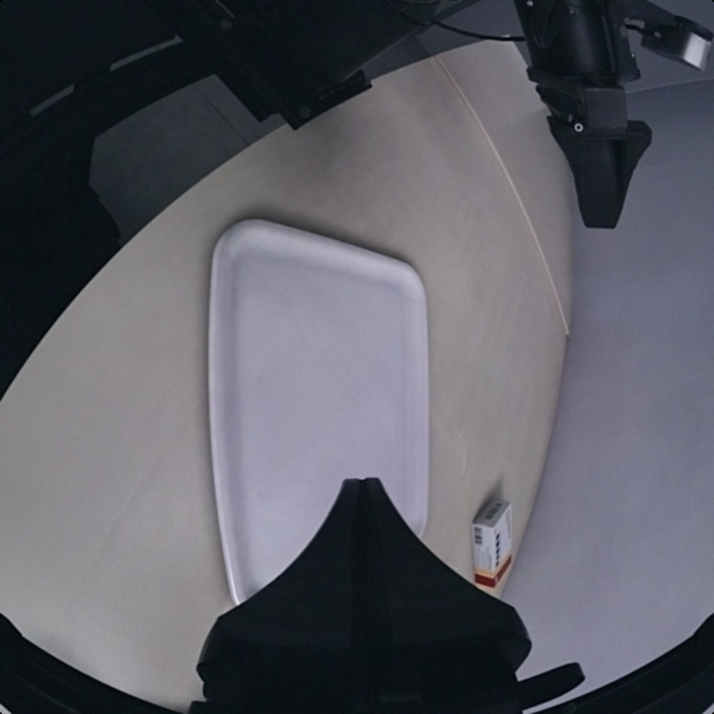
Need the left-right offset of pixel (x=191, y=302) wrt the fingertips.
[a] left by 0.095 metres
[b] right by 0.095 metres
a

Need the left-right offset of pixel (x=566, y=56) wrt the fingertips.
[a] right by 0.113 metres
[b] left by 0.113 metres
a

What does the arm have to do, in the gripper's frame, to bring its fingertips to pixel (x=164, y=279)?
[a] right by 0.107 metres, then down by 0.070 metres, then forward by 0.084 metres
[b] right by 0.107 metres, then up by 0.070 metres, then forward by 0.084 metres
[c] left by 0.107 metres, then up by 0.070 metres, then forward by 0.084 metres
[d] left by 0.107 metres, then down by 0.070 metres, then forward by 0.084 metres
c

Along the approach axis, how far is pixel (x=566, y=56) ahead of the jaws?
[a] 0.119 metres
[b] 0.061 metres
b

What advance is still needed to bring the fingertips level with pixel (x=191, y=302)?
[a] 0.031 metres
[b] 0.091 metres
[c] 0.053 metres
b

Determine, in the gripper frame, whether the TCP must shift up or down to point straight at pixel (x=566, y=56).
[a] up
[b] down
a

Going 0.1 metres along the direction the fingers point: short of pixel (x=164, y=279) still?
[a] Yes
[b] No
b

